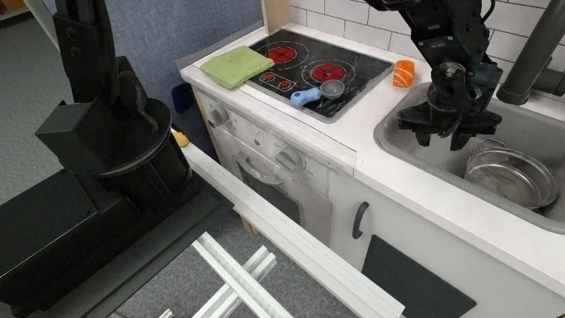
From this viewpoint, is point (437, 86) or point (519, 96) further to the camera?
point (519, 96)

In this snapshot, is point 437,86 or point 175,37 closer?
point 437,86

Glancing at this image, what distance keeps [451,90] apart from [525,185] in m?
0.25

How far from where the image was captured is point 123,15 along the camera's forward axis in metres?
0.52

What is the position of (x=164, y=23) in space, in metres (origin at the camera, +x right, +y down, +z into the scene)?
(-0.237, -0.272, 0.577)

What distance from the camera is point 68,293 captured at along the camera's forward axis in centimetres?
27.6

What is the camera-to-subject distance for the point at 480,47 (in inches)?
8.32

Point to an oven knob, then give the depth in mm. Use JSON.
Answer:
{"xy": [216, 110], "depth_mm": 539}

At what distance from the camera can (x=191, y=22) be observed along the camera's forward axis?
618 millimetres

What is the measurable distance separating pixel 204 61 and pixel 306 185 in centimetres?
32.3

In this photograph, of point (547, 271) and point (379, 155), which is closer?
point (547, 271)

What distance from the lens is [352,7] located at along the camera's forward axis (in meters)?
0.54

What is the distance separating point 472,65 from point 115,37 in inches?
22.21

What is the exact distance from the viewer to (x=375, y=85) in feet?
1.53

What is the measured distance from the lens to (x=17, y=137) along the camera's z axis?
5.002ft

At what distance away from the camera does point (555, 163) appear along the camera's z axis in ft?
1.31

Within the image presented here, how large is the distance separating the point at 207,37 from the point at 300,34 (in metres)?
0.22

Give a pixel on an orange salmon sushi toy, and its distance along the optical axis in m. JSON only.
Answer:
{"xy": [403, 70], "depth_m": 0.446}

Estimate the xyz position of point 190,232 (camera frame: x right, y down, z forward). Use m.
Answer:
(-0.101, 0.080, 0.314)
